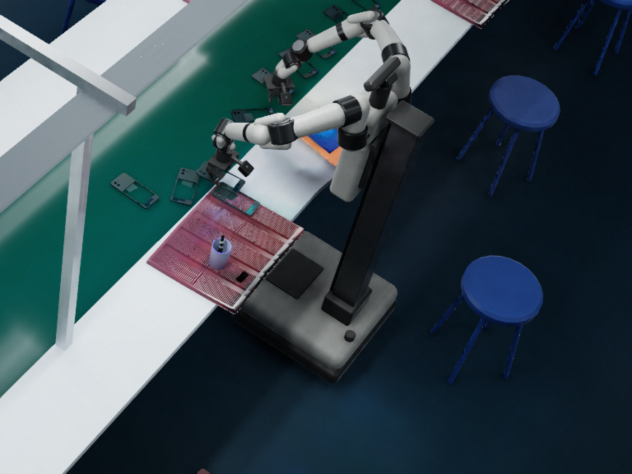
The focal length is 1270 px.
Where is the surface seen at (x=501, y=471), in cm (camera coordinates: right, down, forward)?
(70.1, 88.5, 481.2)

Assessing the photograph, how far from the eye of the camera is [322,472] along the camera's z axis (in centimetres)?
465.1

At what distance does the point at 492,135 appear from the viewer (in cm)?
598.0

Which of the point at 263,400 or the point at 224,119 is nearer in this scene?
the point at 224,119

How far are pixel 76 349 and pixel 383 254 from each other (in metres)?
1.826

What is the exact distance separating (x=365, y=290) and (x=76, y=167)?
71.58 inches

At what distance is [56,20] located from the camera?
231.09 inches

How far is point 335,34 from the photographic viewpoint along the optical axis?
4.435m

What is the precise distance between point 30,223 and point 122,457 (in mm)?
939

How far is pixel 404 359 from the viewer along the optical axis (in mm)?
5051

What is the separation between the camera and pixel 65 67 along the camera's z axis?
3.031m

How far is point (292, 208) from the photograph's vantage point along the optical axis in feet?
14.518

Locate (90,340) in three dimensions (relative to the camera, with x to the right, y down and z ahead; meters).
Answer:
(-0.692, 0.318, 3.915)

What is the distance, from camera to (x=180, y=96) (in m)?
4.667

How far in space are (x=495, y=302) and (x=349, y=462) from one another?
0.804 metres

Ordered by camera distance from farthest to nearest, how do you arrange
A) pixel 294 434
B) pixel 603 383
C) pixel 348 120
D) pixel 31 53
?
pixel 603 383
pixel 294 434
pixel 348 120
pixel 31 53

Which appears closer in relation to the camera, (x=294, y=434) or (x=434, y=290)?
(x=294, y=434)

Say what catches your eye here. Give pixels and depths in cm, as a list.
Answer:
- blue-purple cylinder (220, 261): 413.0 cm
- red ribbed panel (200, 228): 426.6 cm
- stool (510, 297): 476.2 cm
